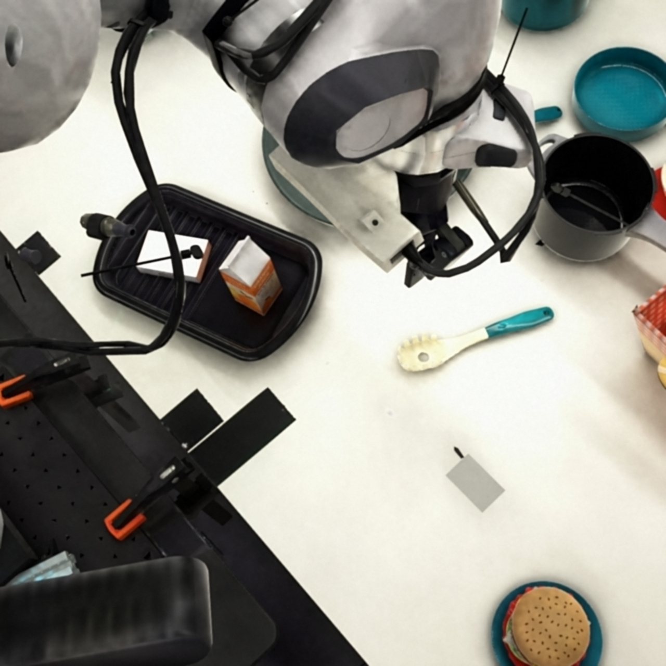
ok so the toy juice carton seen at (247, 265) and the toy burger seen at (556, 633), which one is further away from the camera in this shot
The toy juice carton sits farther back.
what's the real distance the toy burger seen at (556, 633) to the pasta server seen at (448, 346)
30.5 centimeters
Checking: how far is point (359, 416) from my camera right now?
Looks like 92.6 centimeters.
